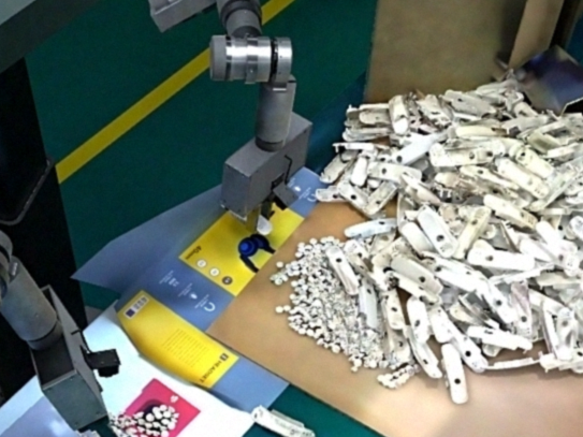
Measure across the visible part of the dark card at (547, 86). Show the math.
Physical size: about 10.2 cm
Edge pixels: (529, 99), (580, 64)
Apparent size = sqrt((580 - 529)^2 + (99 - 64)^2) = 62 px
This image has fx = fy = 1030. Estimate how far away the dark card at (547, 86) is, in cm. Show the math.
Depth = focal length * physical size / apparent size = 1030 * 10.2 / 62 = 169.5 cm
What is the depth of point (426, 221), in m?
1.527
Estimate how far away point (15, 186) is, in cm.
161.4
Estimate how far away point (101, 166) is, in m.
2.708
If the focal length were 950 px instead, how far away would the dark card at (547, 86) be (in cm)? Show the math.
Depth = focal length * physical size / apparent size = 950 * 10.2 / 62 = 156.3 cm
